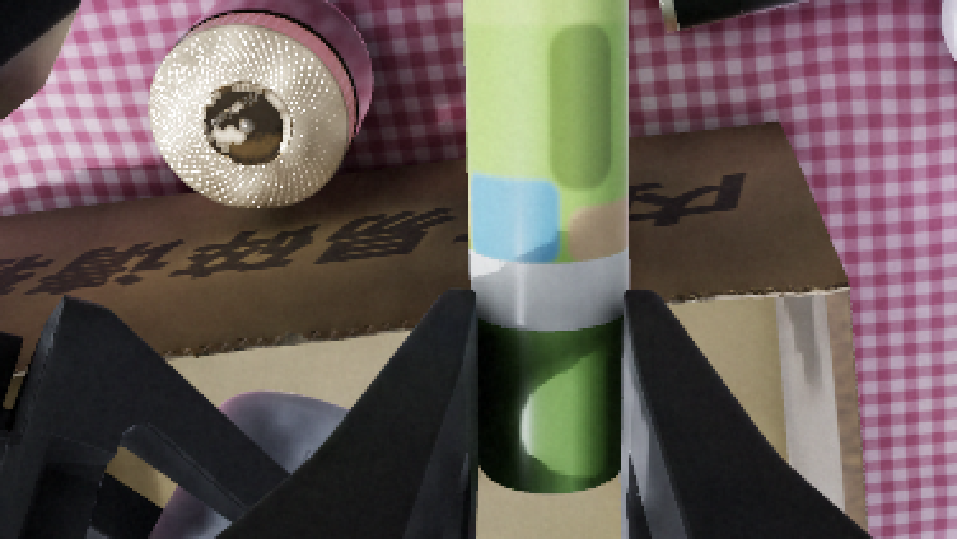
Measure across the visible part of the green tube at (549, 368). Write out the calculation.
Physical span ≈ 2.1 cm
Opposite edges: (549, 264), (549, 492)
Span in the image = 492 - 264 = 228 px
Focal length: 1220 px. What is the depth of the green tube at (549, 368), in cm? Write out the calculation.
Depth = focal length × physical span / span in the image = 1220 × 2.1 / 228 = 11.2 cm
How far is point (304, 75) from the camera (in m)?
0.32
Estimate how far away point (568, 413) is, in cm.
10.6
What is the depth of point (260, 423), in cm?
21.7
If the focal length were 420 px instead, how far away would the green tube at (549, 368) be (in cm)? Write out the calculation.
Depth = focal length × physical span / span in the image = 420 × 2.1 / 228 = 3.9 cm
